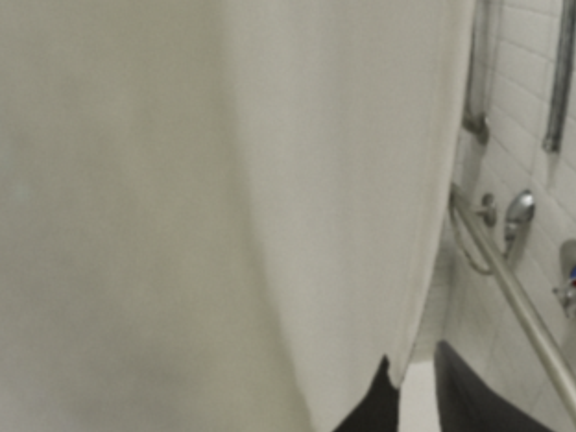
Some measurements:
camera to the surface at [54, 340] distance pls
It's 91 millimetres away.
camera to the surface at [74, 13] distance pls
It's 78 millimetres away.
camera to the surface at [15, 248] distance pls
It's 79 millimetres away.
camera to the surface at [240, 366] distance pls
It's 175 millimetres away.
